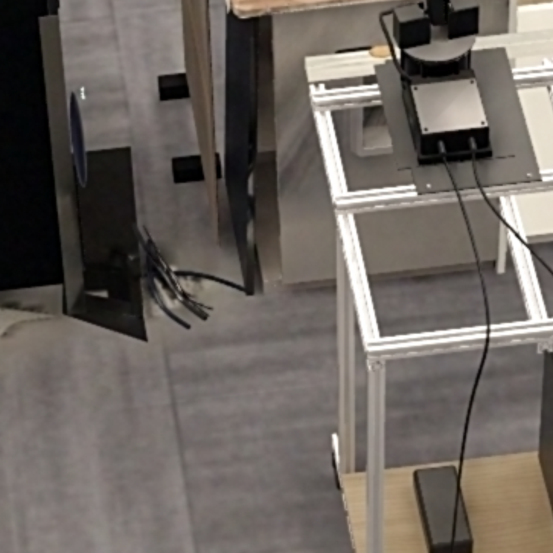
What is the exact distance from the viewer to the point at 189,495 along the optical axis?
456.4 centimetres

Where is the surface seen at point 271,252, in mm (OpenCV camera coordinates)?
(-7, -37, 4856)

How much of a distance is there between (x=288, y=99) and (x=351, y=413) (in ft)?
1.54

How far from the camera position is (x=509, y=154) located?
415.4cm

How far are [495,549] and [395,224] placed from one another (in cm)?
59.4

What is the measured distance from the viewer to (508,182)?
4.12 meters

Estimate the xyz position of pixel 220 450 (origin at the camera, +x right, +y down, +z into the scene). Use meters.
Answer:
(-0.081, 0.249, 4.622)

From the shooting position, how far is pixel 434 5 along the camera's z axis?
4.15 m

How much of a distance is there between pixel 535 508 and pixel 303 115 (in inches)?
25.44

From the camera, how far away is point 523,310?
4801mm

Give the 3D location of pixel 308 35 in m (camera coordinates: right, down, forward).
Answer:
(0.044, -0.332, 4.454)

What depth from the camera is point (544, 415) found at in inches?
172.53

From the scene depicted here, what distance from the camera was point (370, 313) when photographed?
4000 millimetres

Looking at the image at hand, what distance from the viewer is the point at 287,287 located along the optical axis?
15.850 ft

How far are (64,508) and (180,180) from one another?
66.8cm

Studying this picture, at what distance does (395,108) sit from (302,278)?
0.63 m

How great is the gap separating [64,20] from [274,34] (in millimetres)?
898

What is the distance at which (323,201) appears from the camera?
4692mm
